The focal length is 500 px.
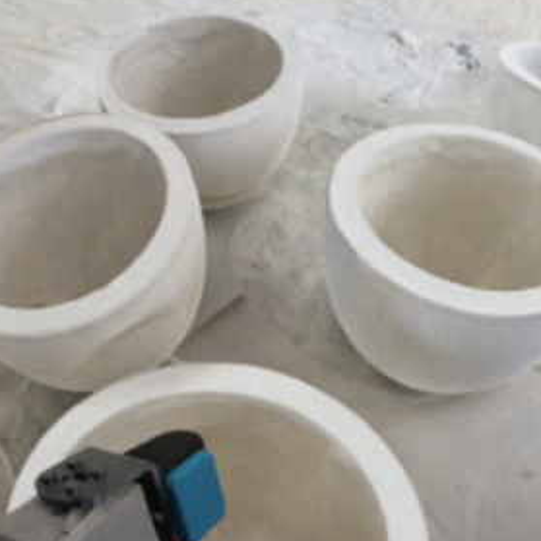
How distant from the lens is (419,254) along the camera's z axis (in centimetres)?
48.6

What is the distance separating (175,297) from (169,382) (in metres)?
0.07

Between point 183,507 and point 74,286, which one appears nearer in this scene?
point 183,507

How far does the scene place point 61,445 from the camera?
0.27m

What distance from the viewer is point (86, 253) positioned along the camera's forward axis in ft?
1.66

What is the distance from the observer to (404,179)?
445 millimetres

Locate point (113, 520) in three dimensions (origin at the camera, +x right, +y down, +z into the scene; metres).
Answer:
(-0.034, 0.054, 0.096)

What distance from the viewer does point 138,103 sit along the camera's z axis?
0.57m

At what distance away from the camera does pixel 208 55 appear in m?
0.58

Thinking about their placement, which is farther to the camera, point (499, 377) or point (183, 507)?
point (499, 377)

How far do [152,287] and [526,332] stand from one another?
24.0 cm

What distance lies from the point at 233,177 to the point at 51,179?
0.598 feet

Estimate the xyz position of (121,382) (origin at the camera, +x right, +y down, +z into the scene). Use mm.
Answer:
(-92, 72, 298)

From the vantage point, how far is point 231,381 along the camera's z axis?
0.30 m

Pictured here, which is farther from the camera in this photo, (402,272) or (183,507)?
(402,272)

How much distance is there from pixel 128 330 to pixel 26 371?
96 mm

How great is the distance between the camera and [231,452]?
0.35 m
